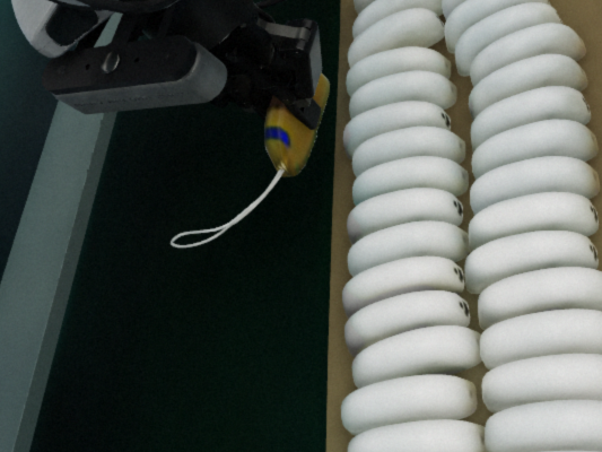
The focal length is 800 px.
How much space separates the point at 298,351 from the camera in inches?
25.73

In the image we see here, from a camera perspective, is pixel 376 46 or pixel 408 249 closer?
pixel 408 249

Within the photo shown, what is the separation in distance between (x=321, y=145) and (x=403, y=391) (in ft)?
0.99

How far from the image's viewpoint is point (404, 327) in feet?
1.82

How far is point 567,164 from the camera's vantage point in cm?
55.0

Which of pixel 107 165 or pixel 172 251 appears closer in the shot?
pixel 172 251

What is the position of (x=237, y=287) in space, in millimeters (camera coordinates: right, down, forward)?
(-55, 54, 721)

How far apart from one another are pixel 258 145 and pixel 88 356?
25.3 cm

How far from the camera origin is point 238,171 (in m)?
0.80

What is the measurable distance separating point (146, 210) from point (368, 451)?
1.335ft

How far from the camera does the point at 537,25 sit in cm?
62.5

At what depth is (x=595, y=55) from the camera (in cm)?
62.3

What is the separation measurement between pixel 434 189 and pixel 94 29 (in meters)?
0.26

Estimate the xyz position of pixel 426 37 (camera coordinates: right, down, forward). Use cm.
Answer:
(11.2, -16.9, 71.1)

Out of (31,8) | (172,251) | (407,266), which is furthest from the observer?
(172,251)

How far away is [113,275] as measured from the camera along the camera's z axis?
2.655 feet

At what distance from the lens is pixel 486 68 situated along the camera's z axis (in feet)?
2.08
